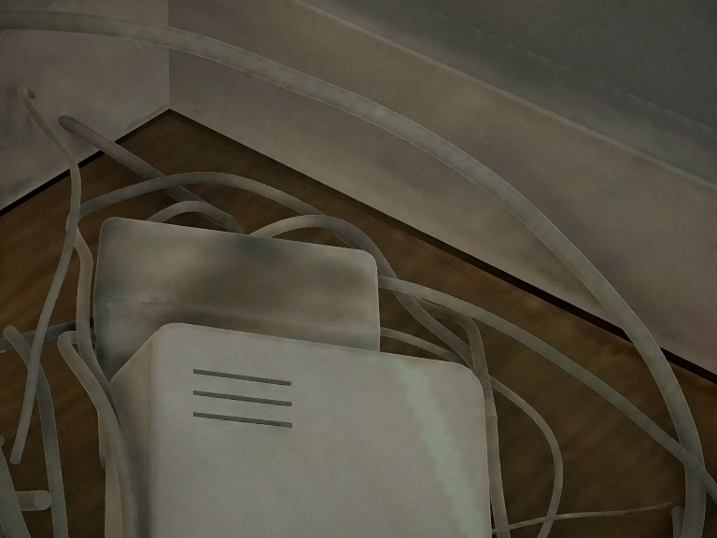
How far off is the spot at pixel [285, 417] from the tangled white cables at pixel [671, 394]? Say it as you would aloud.
Answer: One hundred seven millimetres
between the spot at pixel [331, 430] and the spot at pixel [16, 272] which is further from camera
Answer: The spot at pixel [16, 272]
For the log: distance between the spot at pixel [74, 315] and the spot at pixel [331, 430]? Say it as you would aloud.
Answer: One hundred thirty millimetres
In this image, is the tangled white cables at pixel [671, 394] over 300 millimetres away from the camera?
Answer: Yes
please estimate depth for the spot at pixel [285, 417]
Say it as you would aloud.
Answer: Four hundred sixty-three millimetres
Give me the range from the camera to the spot at pixel [703, 252]. Say it as you would aloud.
Answer: Five hundred fifty-one millimetres
Need depth of the spot at pixel [247, 224] from the camera. Say it as you would aloud.
Answer: Six hundred ten millimetres
How far from the camera would you say the spot at pixel [74, 315] is? Say it as you would aloud.
Answer: Five hundred seventy-nine millimetres
